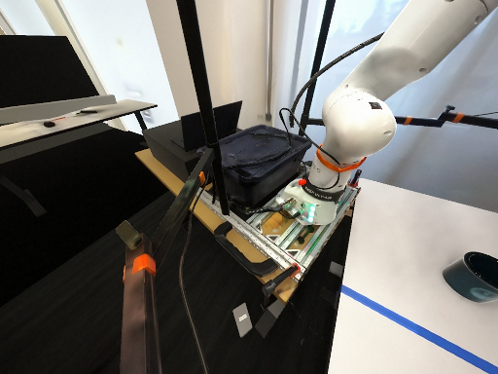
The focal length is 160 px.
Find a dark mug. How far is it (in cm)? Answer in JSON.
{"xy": [477, 267], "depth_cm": 46.0}
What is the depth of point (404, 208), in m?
0.687
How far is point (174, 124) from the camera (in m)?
0.962
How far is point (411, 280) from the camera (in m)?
0.477
